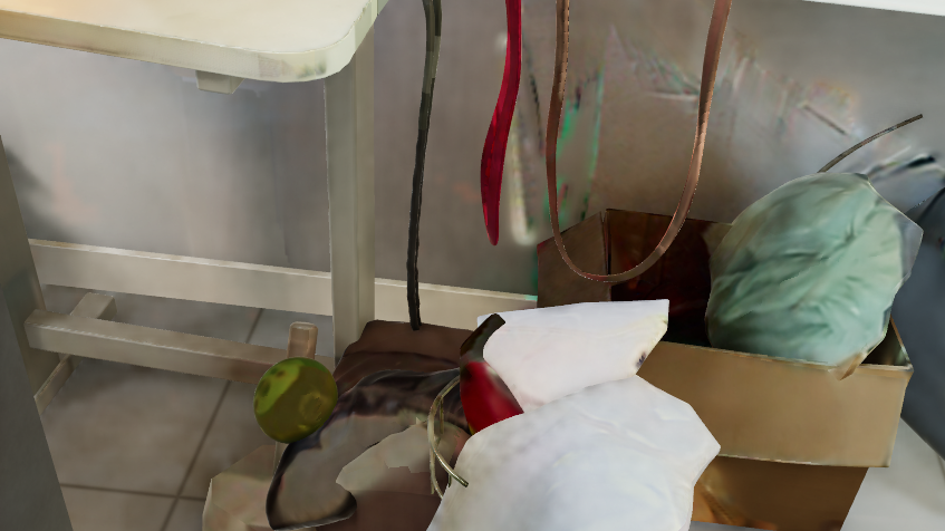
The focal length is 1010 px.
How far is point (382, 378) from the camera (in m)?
1.015
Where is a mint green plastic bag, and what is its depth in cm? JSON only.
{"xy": [764, 298], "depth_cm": 109.1}
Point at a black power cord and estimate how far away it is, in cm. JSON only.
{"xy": [430, 56], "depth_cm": 83.4}
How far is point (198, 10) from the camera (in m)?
0.659
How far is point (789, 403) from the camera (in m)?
1.054
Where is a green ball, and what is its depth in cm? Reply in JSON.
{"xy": [310, 399], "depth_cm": 97.6}
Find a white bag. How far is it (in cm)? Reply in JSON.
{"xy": [569, 472], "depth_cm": 81.9}
